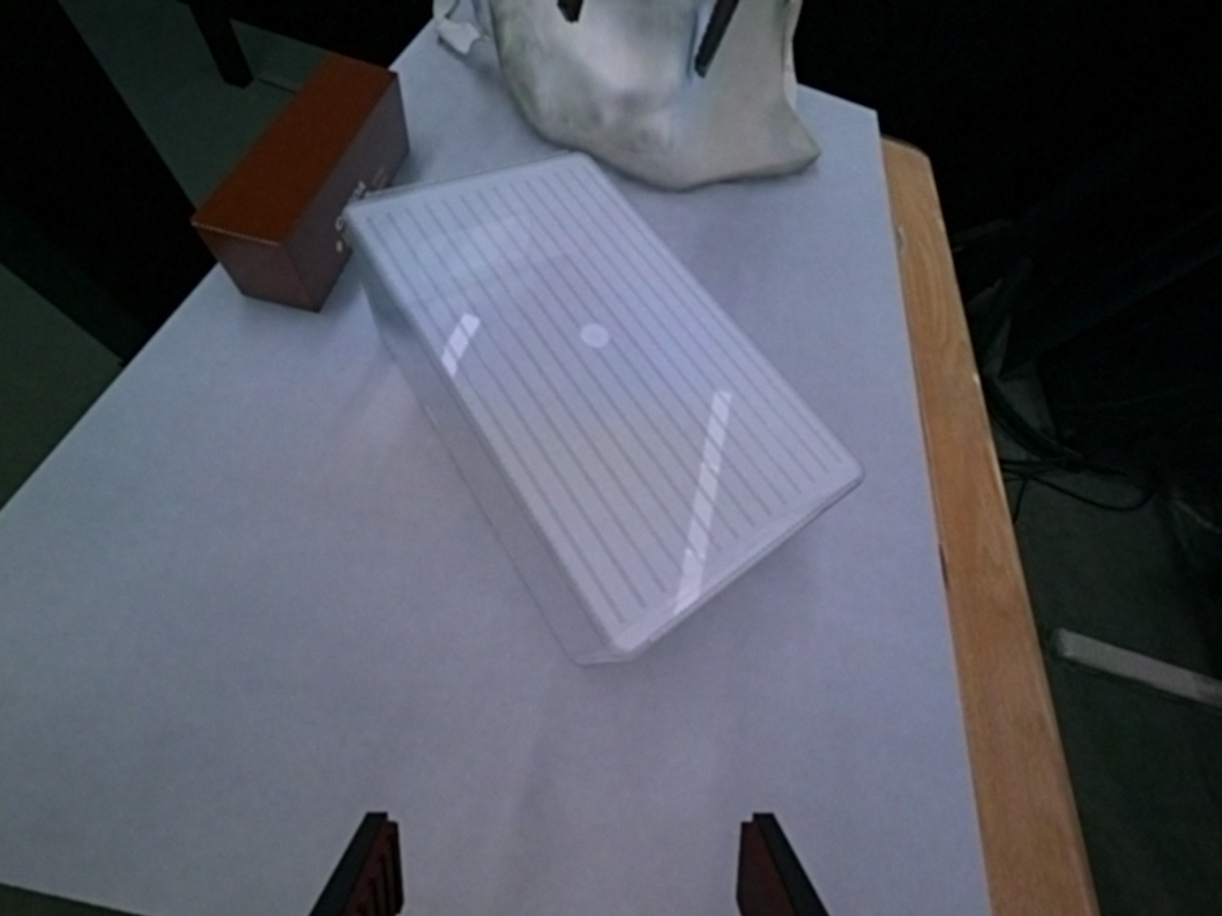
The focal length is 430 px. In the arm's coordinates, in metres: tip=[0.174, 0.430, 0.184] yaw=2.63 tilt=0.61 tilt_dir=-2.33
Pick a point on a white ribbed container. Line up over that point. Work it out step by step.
White ribbed container: pixel (673, 415)
Going straight down, the gripper lands at: (533, 743)
Offset right in the picture ≈ 0.051 m
Offset up in the picture ≈ 0.135 m
Picture right, in the arm's axes = (cos(yaw), sin(yaw)) = (cos(2.63), sin(2.63)) = (-0.872, 0.490)
Picture up, in the arm's axes = (-sin(yaw), cos(yaw)) = (-0.490, -0.872)
Move = offset right × picture right + offset up × picture up = 0.051 × (-0.872, 0.490) + 0.135 × (-0.490, -0.872) = (-0.111, -0.093) m
Target = tip + move = (0.174, 0.430) + (-0.111, -0.093) = (0.063, 0.337) m
Length of the move = √((-0.111)² + (-0.093)²) = 0.145 m
Lined up before the move (within 0.02 m)? 0.145 ≥ 0.02, so no
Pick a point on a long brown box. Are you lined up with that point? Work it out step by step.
Long brown box: pixel (268, 211)
Going straight down, the gripper lands at: (533, 743)
Offset right in the picture ≈ -0.158 m
Offset up in the picture ≈ 0.253 m
Picture right, in the arm's axes = (cos(yaw), sin(yaw)) = (cos(2.63), sin(2.63)) = (-0.872, 0.490)
Picture up, in the arm's axes = (-sin(yaw), cos(yaw)) = (-0.490, -0.872)
Move = offset right × picture right + offset up × picture up = -0.158 × (-0.872, 0.490) + 0.253 × (-0.490, -0.872) = (0.014, -0.298) m
Target = tip + move = (0.174, 0.430) + (0.014, -0.298) = (0.188, 0.132) m
Length of the move = √(0.014² + (-0.298)²) = 0.298 m
Lined up (within 0.02 m)? 0.298 ≥ 0.02, so no
